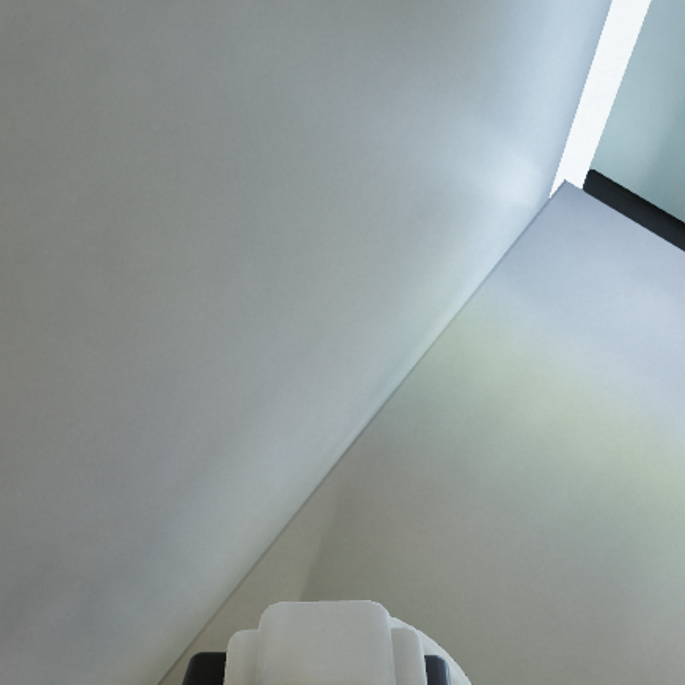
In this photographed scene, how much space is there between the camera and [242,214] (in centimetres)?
21.9

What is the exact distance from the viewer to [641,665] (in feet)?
1.327

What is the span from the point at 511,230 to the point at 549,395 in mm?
83

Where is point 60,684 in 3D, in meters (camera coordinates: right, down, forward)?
(-0.089, 0.108, 0.300)

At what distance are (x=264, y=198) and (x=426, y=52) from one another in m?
0.066

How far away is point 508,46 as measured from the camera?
1.009 ft

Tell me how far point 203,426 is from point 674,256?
0.307m

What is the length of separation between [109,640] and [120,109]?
21.1cm

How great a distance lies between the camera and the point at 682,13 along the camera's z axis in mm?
352

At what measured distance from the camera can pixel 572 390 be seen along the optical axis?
0.459 metres

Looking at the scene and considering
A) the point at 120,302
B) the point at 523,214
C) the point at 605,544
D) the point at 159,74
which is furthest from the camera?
the point at 523,214

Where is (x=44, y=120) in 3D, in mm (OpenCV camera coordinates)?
(-45, -33, 146)

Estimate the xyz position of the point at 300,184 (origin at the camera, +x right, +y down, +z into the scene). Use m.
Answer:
(-0.010, -0.038, 0.236)

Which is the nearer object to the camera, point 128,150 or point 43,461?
point 128,150

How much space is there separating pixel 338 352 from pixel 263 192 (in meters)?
0.131

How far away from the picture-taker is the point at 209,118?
185 millimetres

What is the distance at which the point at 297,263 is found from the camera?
26.4 centimetres

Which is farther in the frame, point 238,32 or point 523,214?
point 523,214

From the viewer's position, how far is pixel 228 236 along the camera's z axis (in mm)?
219

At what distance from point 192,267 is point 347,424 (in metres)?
0.218

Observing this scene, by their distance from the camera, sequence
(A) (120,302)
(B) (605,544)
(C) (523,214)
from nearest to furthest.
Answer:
(A) (120,302) → (B) (605,544) → (C) (523,214)

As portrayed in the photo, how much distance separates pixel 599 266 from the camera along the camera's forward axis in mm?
488

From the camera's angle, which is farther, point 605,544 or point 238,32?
point 605,544
